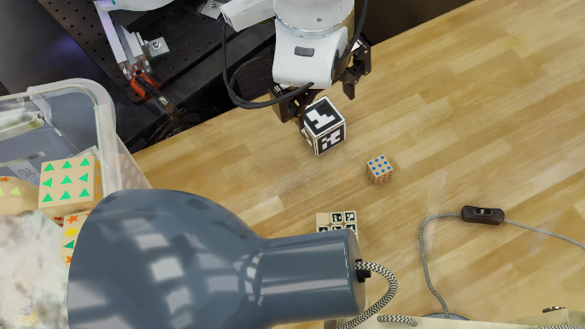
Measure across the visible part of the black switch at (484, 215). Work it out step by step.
Physical span ~ 6.2 cm
Edge pixels: (460, 213), (504, 217)
Apparent span = sqrt((504 - 460)**2 + (217 - 213)**2) = 44 px
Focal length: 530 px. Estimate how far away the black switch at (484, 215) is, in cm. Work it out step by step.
Depth = focal length * physical span / apparent span = 530 * 6.2 / 44 = 74.7 cm
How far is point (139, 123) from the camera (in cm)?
86.5
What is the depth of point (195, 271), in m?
0.308
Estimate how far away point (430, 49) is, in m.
0.912
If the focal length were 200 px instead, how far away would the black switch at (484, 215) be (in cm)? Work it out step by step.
Depth = focal length * physical span / apparent span = 200 * 6.2 / 44 = 28.2 cm
